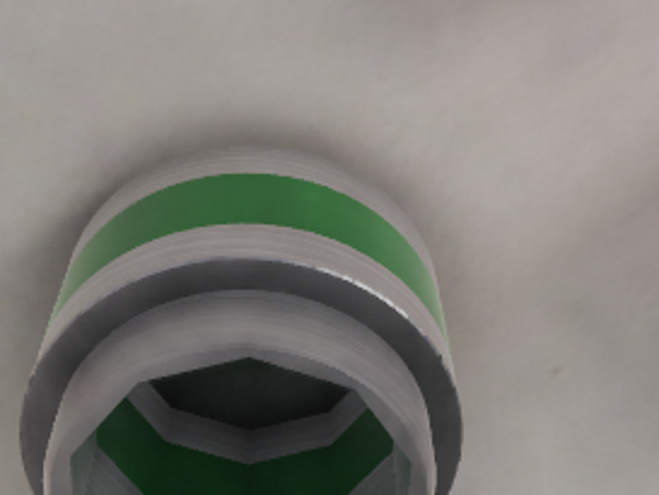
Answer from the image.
What depth would a depth sensor at the camera report for the point at (206, 114)?
a: 17 cm b: 26 cm c: 11 cm d: 7 cm
a
Estimate the true distance between the point at (327, 368) and the jar located at (220, 491).
a: 5 cm b: 9 cm c: 2 cm
a
How far away from the viewer does the jar located at (220, 491) sit?
a: 17 cm b: 24 cm c: 34 cm
a
The point at (8, 100) and the point at (498, 266): distance?
a: 7 cm b: 14 cm
a
For this image, determine the depth of the point at (452, 78).
a: 17 cm b: 10 cm
a
